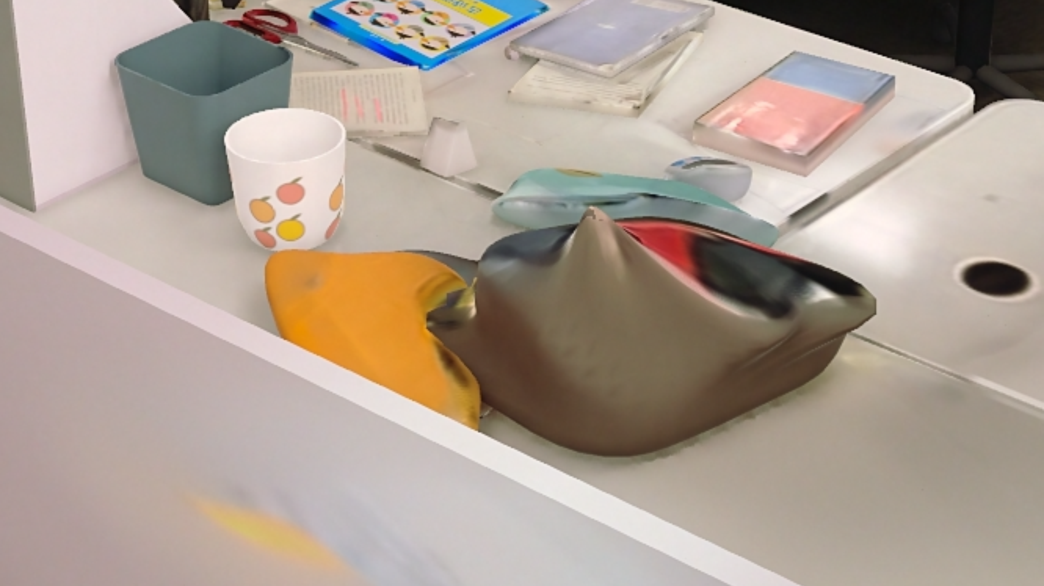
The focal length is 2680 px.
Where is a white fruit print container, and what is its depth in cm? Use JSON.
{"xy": [270, 173], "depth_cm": 250.8}
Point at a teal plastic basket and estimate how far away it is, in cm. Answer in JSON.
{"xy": [199, 69], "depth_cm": 274.1}
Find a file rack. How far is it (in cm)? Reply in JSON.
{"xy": [16, 54], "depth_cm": 256.7}
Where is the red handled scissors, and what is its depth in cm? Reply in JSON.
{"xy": [264, 32], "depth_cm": 298.9}
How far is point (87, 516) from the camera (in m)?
2.33
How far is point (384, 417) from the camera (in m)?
1.99
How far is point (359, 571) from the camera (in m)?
2.08
